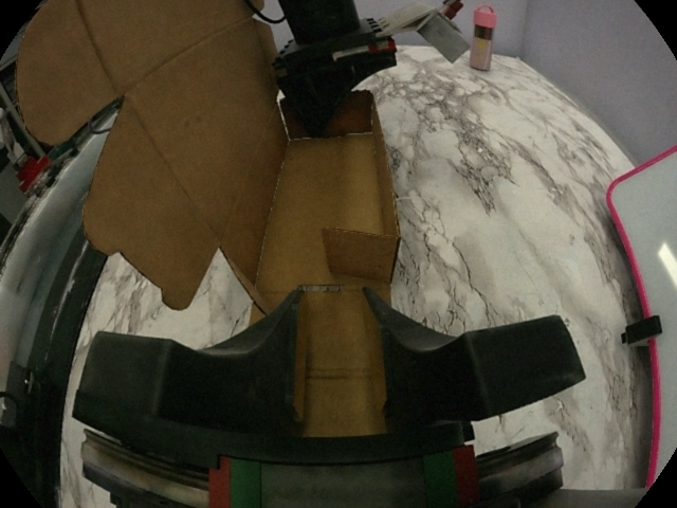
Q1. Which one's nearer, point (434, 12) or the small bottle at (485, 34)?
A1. point (434, 12)

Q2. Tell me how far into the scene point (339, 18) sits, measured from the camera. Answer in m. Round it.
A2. 0.14 metres

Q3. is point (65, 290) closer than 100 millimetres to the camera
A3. no

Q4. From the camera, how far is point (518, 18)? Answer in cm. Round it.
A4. 39 centimetres

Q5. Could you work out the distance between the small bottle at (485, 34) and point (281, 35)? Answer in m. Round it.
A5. 0.49 metres

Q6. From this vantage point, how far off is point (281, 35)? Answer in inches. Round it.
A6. 21 inches

